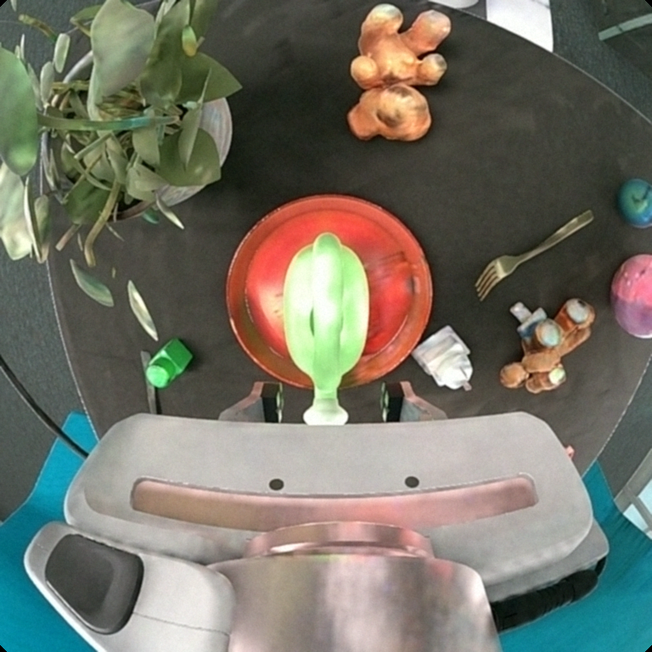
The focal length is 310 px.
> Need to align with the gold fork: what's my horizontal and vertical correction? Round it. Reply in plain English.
That's 19cm right and 5cm up.
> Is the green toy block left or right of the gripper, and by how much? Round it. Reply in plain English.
Close to 17cm left.
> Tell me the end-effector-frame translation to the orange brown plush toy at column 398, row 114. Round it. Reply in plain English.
Should be 5cm right, 18cm up and 11cm forward.
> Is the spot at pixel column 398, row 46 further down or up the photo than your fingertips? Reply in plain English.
In the photo, the spot at pixel column 398, row 46 appears further up.
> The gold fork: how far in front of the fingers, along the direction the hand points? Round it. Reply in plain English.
Around 15cm to go.
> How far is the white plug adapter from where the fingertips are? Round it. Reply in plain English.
The fingertips are 18cm from the white plug adapter.
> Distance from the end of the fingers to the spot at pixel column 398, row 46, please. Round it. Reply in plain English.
Looks like 28cm.
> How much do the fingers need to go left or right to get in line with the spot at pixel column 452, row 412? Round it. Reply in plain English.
Just about 16cm right.
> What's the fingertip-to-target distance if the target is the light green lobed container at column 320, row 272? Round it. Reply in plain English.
7cm away.
